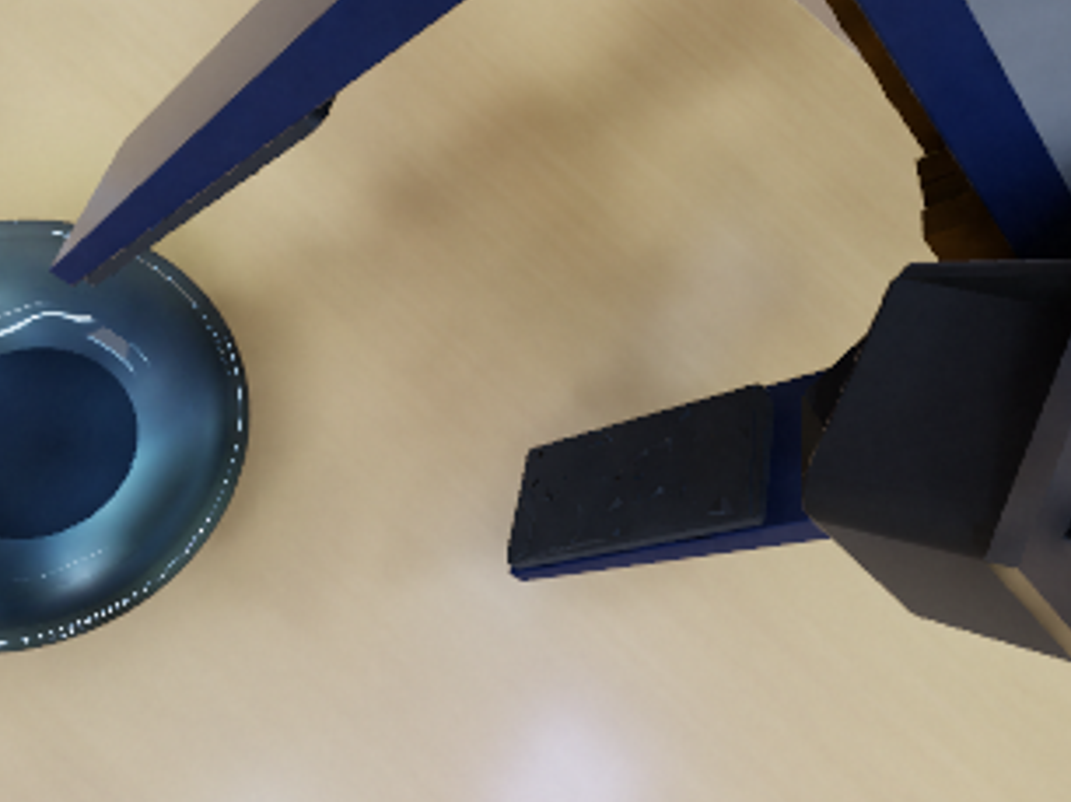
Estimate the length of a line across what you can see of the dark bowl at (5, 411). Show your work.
True size ≈ 9.0 cm
Edge pixels: (5, 220), (5, 654)
Apparent size = 654 - 220 = 434 px
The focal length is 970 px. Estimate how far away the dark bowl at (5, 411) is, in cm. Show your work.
Depth = focal length × true size / apparent size = 970 × 9.0 / 434 = 20.1 cm
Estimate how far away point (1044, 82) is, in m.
0.068
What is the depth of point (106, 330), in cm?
22.1
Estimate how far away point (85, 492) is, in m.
0.211
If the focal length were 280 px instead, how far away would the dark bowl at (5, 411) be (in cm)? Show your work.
Depth = focal length × true size / apparent size = 280 × 9.0 / 434 = 5.8 cm
